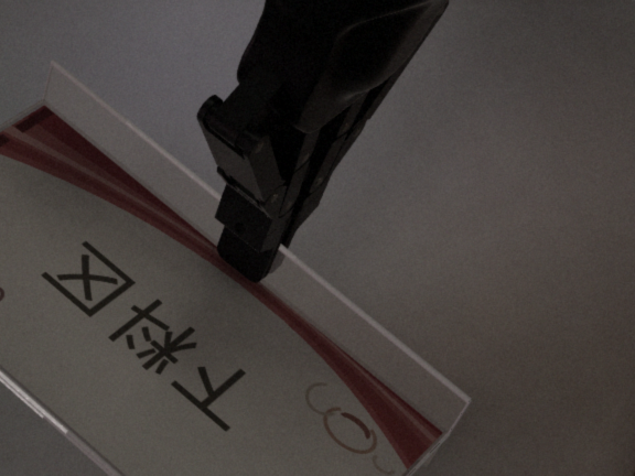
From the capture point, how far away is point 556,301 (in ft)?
2.578

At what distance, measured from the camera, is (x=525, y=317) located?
2.556ft

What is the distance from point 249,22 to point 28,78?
12.2 centimetres

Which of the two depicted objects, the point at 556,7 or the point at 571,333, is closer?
the point at 571,333

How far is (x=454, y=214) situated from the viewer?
2.678 feet

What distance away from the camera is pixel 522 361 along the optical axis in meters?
0.763

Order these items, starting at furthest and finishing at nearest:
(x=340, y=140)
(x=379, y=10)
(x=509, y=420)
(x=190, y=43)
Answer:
(x=190, y=43) > (x=509, y=420) > (x=340, y=140) > (x=379, y=10)

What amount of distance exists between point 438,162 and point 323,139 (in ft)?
0.883

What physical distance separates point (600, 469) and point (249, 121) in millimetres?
299

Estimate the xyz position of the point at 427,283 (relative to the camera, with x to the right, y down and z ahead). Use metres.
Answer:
(0.052, 0.022, 0.789)

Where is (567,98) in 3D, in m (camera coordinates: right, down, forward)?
(0.129, -0.072, 0.868)

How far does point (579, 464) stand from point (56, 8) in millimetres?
375

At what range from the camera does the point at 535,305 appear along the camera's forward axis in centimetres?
78.4

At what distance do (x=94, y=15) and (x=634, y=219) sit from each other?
0.304m

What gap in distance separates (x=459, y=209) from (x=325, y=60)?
0.328 meters

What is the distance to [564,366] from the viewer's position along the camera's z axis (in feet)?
2.503

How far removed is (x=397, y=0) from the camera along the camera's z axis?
0.478 metres

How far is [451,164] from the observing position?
32.92 inches

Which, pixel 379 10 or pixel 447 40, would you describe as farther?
pixel 447 40

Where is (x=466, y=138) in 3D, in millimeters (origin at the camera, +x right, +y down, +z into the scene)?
(76, -51, 848)

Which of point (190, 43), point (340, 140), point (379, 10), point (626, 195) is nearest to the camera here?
point (379, 10)

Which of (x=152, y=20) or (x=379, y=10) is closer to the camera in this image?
(x=379, y=10)

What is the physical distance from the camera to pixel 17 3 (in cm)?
89.6
